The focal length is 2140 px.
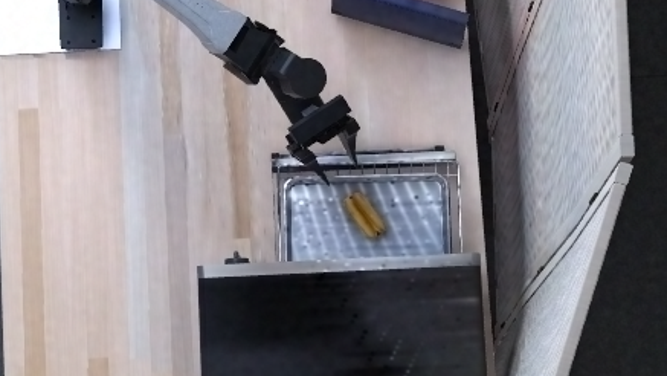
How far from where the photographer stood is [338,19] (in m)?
3.428

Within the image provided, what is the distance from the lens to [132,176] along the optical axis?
3.379 meters

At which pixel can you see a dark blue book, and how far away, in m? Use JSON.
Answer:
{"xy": [357, 5], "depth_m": 3.345}

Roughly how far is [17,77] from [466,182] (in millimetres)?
736

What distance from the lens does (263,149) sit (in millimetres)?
3387

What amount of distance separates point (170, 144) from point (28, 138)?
0.227 meters

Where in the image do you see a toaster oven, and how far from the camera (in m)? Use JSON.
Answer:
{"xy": [335, 343], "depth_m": 3.111}

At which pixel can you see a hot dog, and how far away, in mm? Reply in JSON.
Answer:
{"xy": [360, 207], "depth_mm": 3242}

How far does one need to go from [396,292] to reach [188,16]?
505 millimetres

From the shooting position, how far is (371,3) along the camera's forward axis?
10.879 feet

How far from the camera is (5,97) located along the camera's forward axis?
3.403 m

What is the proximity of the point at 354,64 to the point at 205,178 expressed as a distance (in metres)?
0.300

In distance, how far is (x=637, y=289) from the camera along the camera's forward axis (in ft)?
13.561

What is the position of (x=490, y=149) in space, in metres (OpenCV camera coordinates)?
(0.307, -0.076, 4.185)

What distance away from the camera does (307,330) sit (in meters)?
3.115

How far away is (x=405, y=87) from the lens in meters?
3.407

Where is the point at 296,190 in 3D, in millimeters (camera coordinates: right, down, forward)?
(-56, 3, 3263)
